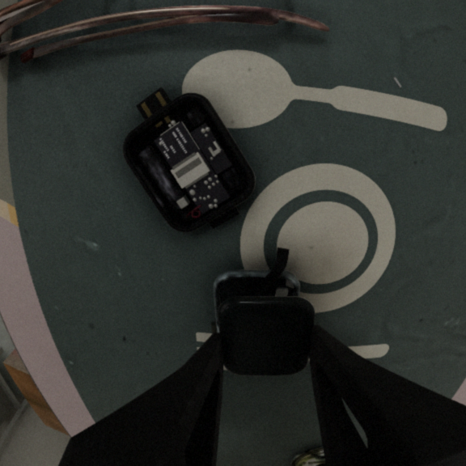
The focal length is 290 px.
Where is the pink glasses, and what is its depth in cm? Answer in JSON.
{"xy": [233, 11], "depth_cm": 7.8}
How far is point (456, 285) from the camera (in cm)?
13.5
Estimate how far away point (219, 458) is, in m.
0.199
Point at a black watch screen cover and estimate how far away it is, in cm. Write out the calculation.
Location: (256, 341)
Endpoints: (220, 336), (311, 336)
Apparent size = 311 - 220 = 91 px
Actual size ≈ 3.5 cm
Depth = focal length × actual size / apparent size = 290 × 3.5 / 91 = 11.2 cm
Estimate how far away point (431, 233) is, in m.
0.124
